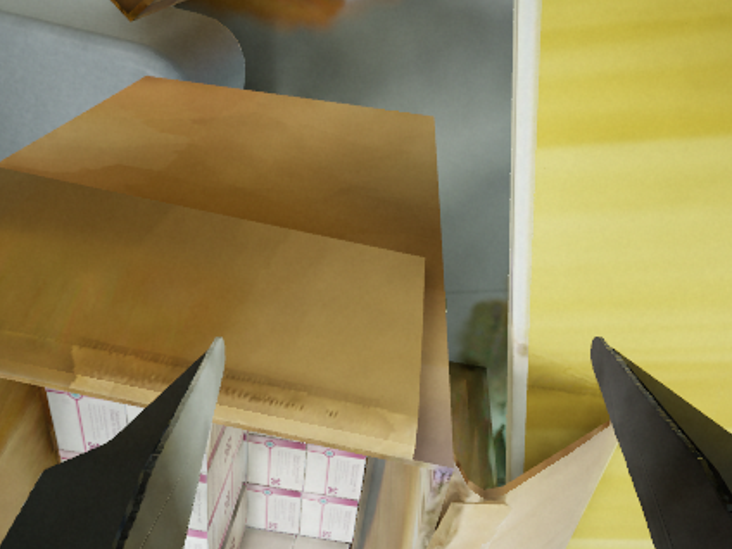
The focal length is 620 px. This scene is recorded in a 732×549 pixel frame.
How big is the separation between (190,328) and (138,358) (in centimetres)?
2.0

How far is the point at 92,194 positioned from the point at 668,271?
0.775 ft

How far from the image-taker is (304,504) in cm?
56.3

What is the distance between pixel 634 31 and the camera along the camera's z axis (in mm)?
188

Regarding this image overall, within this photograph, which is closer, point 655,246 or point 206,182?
point 655,246

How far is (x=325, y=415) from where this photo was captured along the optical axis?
194mm

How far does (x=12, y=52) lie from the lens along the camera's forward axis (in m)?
0.594

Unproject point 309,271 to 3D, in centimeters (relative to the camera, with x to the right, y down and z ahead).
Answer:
(-2.2, -0.1, 24.8)

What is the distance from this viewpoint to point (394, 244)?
30.8cm

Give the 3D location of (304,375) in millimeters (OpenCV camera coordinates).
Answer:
(-20, 33, 202)

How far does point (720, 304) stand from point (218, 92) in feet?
1.187

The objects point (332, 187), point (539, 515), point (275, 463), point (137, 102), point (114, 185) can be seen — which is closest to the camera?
point (539, 515)

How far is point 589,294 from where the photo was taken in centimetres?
23.6

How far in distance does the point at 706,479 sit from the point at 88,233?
232 millimetres

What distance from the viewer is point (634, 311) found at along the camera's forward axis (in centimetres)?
23.8

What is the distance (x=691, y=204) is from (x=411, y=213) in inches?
5.95

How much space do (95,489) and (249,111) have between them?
39.6 cm

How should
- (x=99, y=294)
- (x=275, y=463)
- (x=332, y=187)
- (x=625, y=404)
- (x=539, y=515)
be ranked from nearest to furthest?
(x=625, y=404) < (x=99, y=294) < (x=539, y=515) < (x=332, y=187) < (x=275, y=463)

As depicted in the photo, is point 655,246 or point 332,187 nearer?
point 655,246

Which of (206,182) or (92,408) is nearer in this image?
(206,182)

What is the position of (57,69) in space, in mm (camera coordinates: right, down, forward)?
(-296, -196, 599)

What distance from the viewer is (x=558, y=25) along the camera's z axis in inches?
7.44

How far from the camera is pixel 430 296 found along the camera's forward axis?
0.276 m
